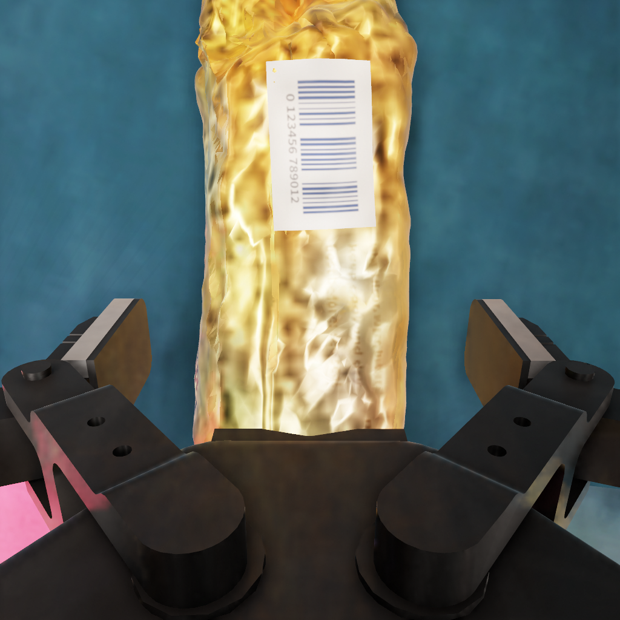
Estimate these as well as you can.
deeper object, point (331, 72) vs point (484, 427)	point (331, 72)
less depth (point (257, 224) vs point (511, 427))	point (511, 427)
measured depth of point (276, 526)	2.8 inches
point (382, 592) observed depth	2.4 inches
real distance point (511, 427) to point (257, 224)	3.1 inches
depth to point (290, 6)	6.5 inches
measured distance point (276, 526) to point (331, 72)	4.1 inches
